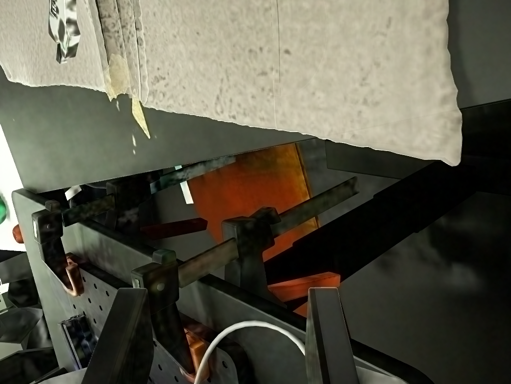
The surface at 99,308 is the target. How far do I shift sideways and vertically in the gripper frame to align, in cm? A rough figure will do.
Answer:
left by 16 and down by 25
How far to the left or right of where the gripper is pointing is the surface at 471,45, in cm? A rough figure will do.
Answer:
right by 9
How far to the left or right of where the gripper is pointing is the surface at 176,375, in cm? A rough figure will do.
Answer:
left by 6
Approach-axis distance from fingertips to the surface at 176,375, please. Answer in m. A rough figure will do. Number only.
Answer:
0.23
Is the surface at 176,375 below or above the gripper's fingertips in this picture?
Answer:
below
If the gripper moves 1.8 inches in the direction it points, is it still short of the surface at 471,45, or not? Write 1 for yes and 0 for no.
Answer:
1
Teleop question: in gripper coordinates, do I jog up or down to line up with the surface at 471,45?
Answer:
up
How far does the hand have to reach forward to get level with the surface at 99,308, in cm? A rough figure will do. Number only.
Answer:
32
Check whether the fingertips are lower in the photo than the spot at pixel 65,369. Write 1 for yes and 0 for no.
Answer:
0
